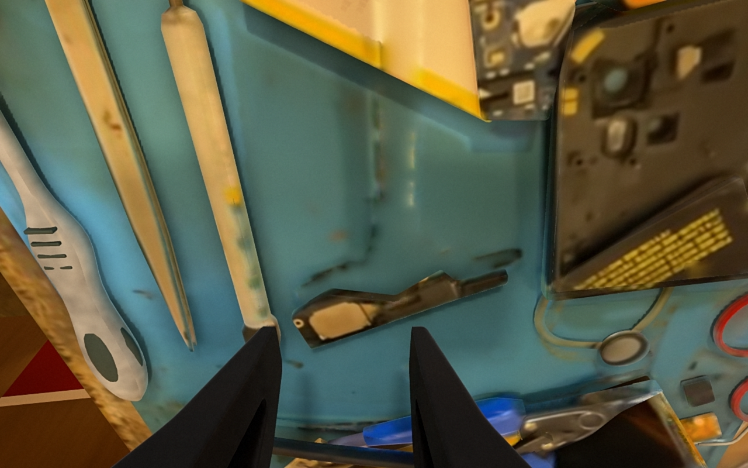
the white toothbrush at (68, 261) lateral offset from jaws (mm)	79 left
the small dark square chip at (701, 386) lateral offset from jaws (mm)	125 right
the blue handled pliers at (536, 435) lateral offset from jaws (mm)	65 right
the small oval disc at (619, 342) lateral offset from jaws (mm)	88 right
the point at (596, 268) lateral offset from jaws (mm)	70 right
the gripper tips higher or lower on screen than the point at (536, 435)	higher
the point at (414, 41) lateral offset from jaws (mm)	15 right
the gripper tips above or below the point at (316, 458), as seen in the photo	above
